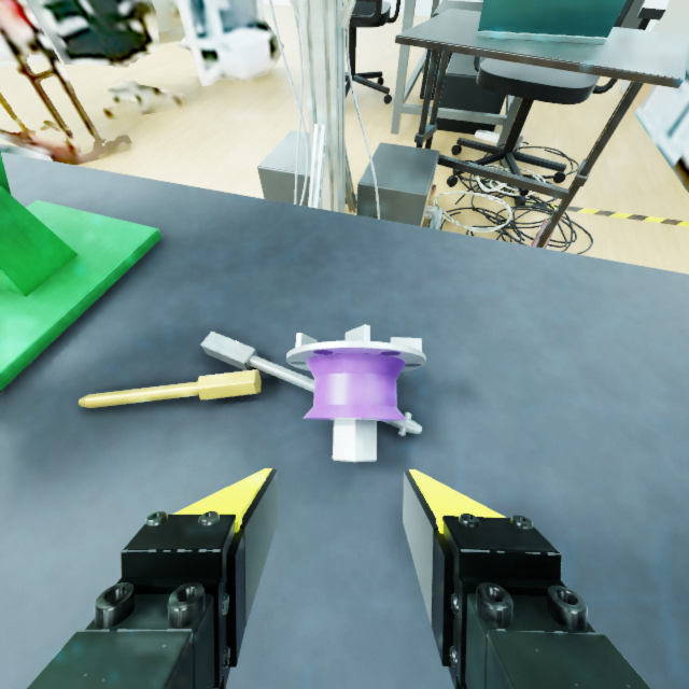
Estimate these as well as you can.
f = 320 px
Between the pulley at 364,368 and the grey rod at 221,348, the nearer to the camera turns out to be the pulley.
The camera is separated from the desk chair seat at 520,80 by 129 cm.
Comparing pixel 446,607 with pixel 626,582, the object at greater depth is pixel 626,582.
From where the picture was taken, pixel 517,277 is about 25 cm away.
